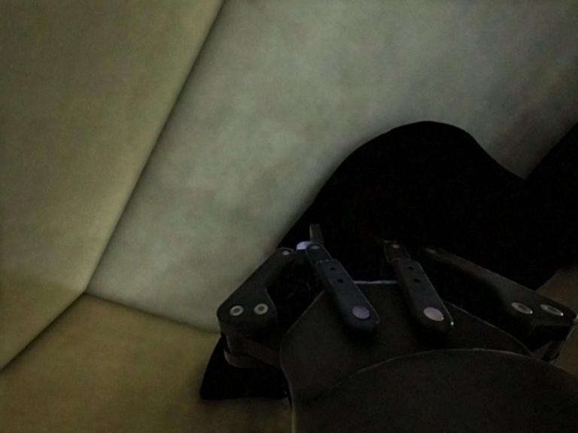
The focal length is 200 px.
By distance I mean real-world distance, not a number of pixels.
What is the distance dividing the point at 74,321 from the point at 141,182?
0.15 metres

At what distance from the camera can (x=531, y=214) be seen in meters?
0.16

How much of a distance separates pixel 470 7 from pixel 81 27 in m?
0.27

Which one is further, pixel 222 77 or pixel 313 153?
pixel 313 153

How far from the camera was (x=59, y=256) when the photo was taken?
5.23 inches

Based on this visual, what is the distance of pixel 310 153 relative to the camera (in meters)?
0.20

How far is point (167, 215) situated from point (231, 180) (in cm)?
7.1

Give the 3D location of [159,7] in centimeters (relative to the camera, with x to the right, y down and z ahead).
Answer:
(-5.9, -9.6, 9.4)

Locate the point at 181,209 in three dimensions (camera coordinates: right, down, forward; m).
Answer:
(-0.104, -0.007, 0.198)

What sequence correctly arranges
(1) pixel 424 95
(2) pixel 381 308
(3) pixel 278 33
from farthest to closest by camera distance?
(1) pixel 424 95
(3) pixel 278 33
(2) pixel 381 308

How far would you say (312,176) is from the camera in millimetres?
205

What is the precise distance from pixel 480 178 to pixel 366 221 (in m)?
0.09

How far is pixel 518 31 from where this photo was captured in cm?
18.2

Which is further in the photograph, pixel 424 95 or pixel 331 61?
pixel 424 95

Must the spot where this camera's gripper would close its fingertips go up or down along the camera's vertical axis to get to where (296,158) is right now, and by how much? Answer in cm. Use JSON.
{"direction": "up", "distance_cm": 7.0}

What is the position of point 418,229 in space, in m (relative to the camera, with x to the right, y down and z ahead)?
(0.109, 0.011, 0.171)

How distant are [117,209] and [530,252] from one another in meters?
0.35

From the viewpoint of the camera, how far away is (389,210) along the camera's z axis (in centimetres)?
17.3

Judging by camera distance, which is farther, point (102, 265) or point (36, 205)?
point (102, 265)

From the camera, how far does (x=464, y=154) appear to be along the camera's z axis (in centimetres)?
15.7

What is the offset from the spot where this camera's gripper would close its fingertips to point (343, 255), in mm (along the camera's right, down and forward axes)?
(7, 21, 15)

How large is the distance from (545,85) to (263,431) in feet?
1.48

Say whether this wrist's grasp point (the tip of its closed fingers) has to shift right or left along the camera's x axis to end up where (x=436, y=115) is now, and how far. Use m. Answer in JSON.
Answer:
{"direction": "right", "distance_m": 0.101}

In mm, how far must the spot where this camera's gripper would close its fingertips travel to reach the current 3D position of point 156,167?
171

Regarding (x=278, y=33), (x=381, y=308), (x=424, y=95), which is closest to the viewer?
(x=381, y=308)

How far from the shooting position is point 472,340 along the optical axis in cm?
6.9

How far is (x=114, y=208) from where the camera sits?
171mm
